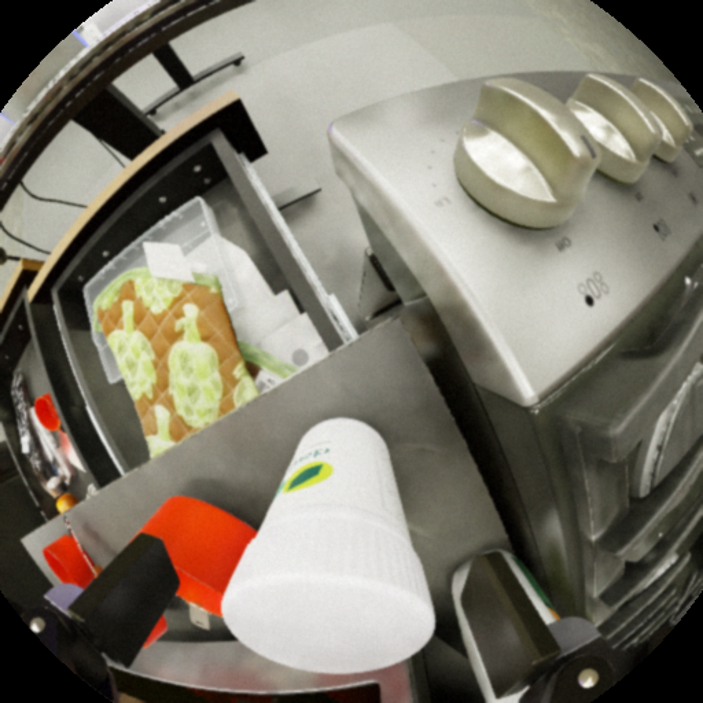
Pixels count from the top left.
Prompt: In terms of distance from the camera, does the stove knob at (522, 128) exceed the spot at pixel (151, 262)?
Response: no

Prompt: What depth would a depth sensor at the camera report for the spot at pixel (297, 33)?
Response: 868 mm

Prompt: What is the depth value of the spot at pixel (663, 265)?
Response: 69 mm

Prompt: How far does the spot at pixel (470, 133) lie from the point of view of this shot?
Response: 72 mm

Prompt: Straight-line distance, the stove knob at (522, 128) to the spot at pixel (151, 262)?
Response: 257 mm

